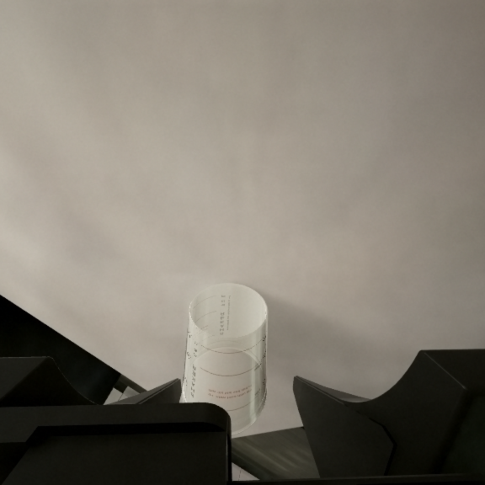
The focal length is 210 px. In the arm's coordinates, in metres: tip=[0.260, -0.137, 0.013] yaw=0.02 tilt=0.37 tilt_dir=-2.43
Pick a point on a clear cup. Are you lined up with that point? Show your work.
Clear cup: at (234, 326)
Going straight down, the gripper lands at: (246, 347)
Offset right in the image ≈ -0.012 m
Offset up in the image ≈ 0.012 m
Image right, in the arm's axes = (cos(yaw), sin(yaw)) = (cos(0.02), sin(0.02)) = (1.000, 0.020)
Image up, in the arm's axes = (-sin(yaw), cos(yaw)) = (-0.020, 1.000)
Move = offset right × image right + offset up × image up = -0.012 × (1.000, 0.020) + 0.012 × (-0.020, 1.000) = (-0.012, 0.012) m
Target = tip + move = (0.260, -0.137) + (-0.012, 0.012) = (0.248, -0.125) m
Distance to move = √((-0.012)² + 0.012²) = 0.017 m
Lined up (within 0.02 m)? 0.017 < 0.02, so yes
